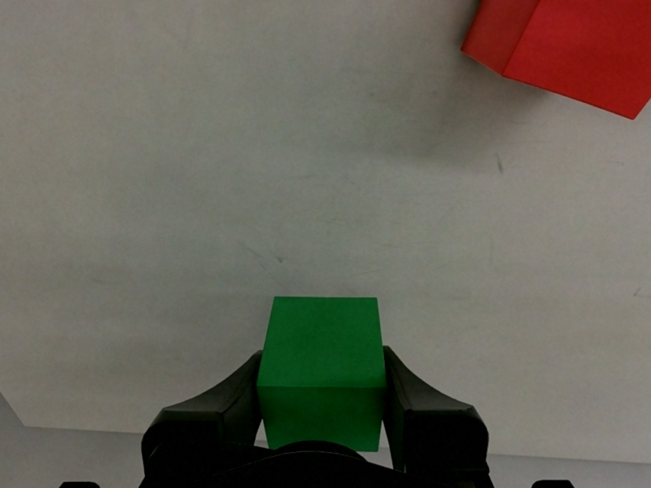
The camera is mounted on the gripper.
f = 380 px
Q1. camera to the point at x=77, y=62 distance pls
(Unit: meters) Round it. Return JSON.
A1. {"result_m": 0.17}

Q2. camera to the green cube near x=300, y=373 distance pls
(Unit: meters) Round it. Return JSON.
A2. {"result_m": 0.15}

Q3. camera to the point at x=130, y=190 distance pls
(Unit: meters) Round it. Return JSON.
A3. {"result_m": 0.20}

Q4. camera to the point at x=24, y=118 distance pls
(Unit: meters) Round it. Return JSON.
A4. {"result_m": 0.18}

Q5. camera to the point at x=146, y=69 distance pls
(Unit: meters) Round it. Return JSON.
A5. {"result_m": 0.17}

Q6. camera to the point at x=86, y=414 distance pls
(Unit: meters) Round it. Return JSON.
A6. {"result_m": 0.33}

